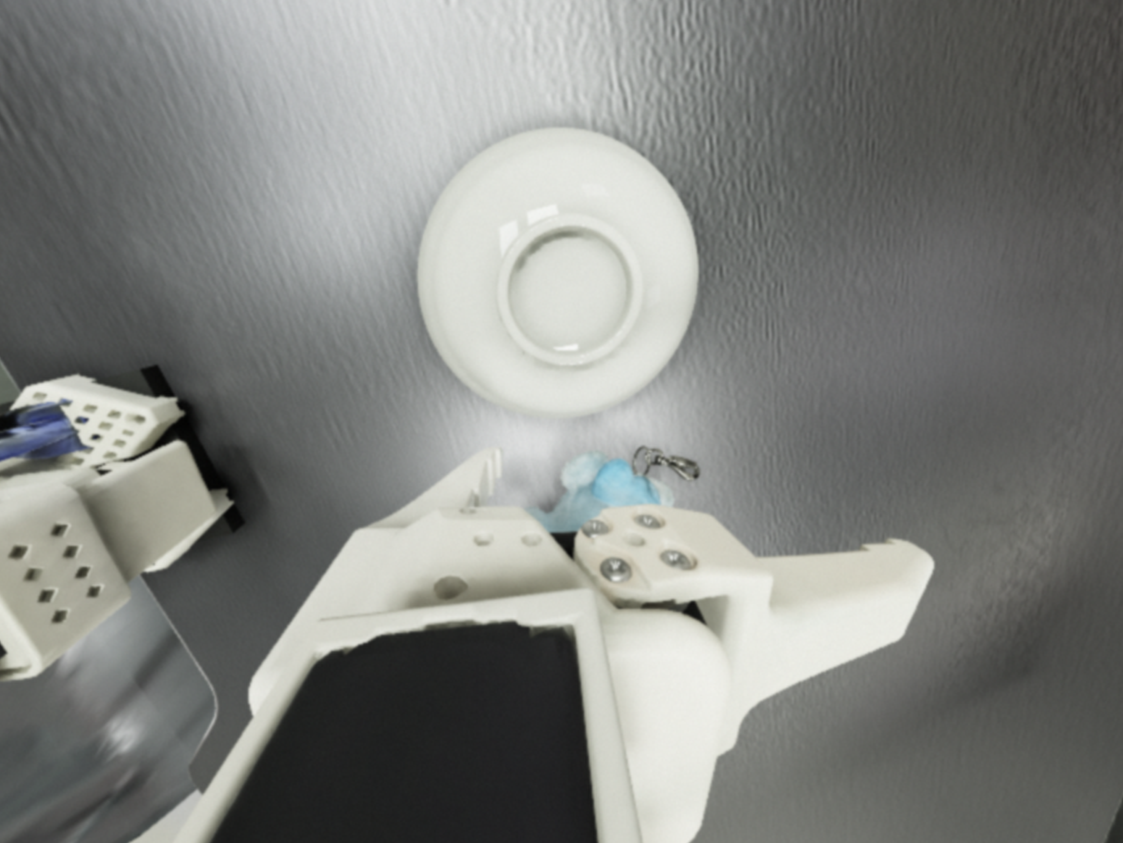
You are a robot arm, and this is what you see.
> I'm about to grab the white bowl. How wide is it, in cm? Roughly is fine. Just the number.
12
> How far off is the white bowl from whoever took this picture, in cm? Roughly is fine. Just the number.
15
